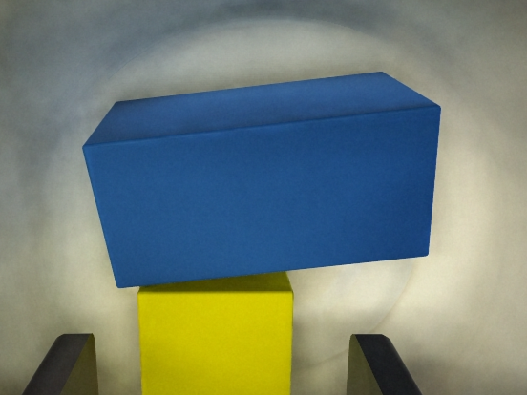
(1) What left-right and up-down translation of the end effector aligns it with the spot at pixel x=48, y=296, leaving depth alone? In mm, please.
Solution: left by 42, up by 6
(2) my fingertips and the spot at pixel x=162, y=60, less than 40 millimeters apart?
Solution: no
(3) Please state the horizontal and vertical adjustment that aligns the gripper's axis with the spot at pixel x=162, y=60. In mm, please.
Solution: left by 13, up by 60
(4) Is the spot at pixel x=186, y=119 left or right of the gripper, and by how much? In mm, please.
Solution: left by 7
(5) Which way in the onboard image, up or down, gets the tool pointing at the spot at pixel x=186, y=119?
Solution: up
